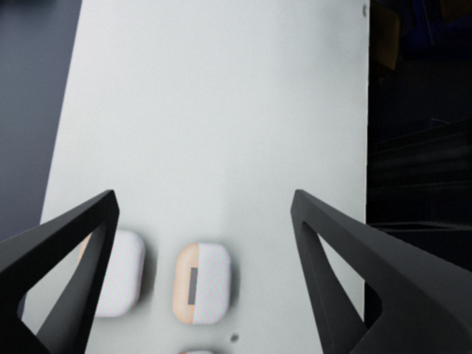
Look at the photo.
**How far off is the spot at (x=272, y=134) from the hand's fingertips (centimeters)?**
15.3 centimeters

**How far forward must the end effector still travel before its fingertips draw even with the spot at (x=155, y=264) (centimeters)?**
3.8 centimeters

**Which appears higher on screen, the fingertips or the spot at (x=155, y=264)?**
the fingertips

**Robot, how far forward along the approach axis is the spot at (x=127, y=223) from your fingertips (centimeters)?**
5.7 centimeters

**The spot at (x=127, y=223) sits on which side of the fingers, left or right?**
left

